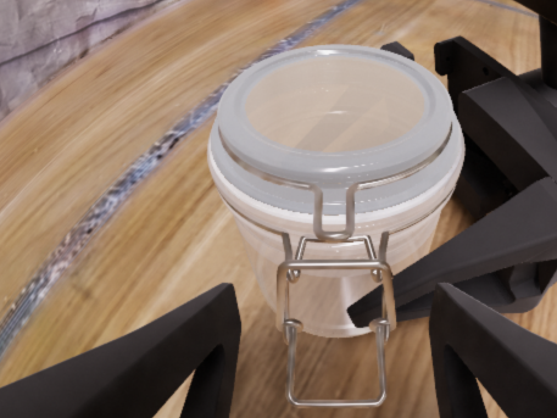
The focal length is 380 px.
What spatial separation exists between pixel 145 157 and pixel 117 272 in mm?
90

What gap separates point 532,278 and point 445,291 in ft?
0.249

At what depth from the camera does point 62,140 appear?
0.285 metres

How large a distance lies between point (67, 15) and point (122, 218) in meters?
0.328

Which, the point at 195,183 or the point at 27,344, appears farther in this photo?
the point at 195,183

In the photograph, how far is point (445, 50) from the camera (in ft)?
0.506

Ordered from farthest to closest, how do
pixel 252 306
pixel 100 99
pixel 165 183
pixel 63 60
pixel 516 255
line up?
pixel 63 60, pixel 100 99, pixel 165 183, pixel 252 306, pixel 516 255

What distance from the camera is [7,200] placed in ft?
0.813

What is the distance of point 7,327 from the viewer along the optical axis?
173mm

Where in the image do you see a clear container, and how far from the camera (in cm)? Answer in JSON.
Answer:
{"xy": [357, 148], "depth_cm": 8.9}

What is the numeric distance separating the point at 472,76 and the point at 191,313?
154mm

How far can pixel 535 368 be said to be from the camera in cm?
3.5

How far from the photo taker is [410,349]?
0.456 feet

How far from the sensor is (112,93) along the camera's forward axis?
0.324 m

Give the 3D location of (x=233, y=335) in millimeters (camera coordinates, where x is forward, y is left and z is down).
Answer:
(85, 11, 29)

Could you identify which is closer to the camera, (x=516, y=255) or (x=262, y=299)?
(x=516, y=255)

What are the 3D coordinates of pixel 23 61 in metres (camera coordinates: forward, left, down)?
(0.351, 0.298, -0.171)

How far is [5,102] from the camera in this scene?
35.4 cm
